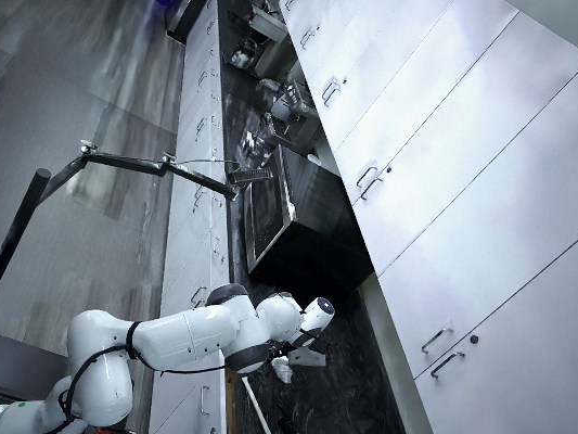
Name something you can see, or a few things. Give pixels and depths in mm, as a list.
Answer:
- robot desk (25, 374): 1412 mm
- cabinet door (499, 231): 1423 mm

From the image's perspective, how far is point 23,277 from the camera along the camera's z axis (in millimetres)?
2605

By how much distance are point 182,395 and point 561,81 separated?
1.74 metres

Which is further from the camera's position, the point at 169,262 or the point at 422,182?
the point at 169,262

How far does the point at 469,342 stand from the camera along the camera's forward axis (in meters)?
1.36

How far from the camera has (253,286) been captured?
2140 millimetres

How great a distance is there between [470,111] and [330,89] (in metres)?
1.16

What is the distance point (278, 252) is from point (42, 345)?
1201 mm

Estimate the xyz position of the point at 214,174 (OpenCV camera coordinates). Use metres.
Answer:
(-0.423, -0.242, 2.975)

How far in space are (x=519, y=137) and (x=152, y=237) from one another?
2.47 m

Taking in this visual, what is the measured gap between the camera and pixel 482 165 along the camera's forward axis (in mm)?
1581

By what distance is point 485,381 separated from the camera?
1277mm

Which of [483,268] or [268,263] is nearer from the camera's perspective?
[483,268]

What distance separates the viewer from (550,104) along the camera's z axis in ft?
4.74

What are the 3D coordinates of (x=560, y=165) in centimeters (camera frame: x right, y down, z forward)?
(69.9, -13.3, 133.8)

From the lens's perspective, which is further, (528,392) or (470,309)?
(470,309)

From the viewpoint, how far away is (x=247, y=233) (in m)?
2.31

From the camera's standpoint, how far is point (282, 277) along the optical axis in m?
2.17
